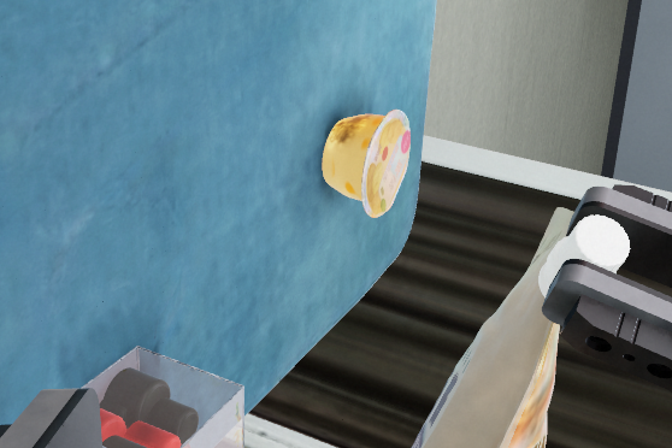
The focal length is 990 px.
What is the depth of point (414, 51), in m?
0.94
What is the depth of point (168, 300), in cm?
63.5
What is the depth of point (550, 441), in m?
1.31
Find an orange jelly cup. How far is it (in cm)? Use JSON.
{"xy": [378, 172], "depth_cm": 79.5}
